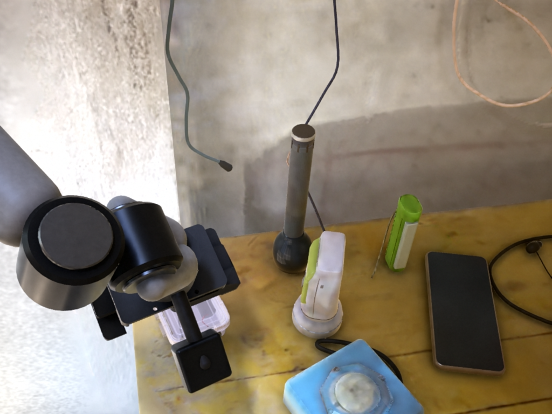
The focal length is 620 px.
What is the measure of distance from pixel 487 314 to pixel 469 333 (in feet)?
0.13

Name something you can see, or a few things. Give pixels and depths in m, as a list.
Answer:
- black phone (466, 296): 0.738 m
- black neckband earphones (501, 296): 0.747 m
- black hanging cable (336, 71): 0.716 m
- dark grey rod (295, 262): 0.747 m
- slim green box (397, 248): 0.746 m

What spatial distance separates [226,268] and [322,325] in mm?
147

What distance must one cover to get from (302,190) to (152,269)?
27.2 centimetres

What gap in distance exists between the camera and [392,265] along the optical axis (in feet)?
2.52

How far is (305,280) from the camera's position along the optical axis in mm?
635

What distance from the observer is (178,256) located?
458 mm

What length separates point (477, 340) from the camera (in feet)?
2.28

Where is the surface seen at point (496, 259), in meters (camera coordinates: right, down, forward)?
(0.280, 0.067, 0.788)

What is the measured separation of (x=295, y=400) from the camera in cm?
61.4

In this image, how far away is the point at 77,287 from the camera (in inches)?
15.37

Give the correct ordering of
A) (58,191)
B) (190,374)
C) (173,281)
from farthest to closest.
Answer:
(190,374), (173,281), (58,191)

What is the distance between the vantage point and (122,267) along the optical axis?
0.44 meters

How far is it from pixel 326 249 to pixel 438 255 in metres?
0.21

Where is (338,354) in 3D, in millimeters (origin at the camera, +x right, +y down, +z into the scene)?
(65, 154, 646)

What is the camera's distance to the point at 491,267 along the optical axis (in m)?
0.78

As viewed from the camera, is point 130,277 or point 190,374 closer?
point 130,277
